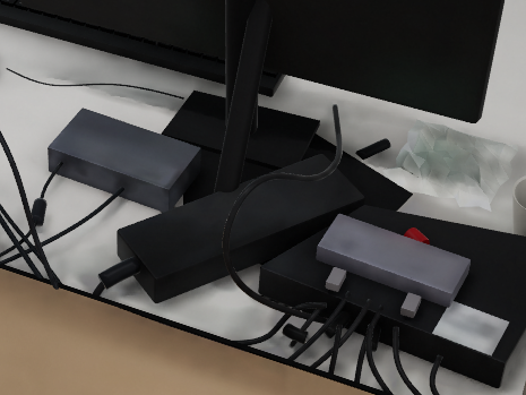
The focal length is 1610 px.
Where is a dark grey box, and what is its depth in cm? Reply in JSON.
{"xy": [132, 160], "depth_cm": 173.9}
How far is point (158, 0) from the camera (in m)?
1.735
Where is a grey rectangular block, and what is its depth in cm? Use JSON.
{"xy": [359, 238], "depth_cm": 162.2}
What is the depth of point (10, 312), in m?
1.610
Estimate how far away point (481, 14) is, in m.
1.592
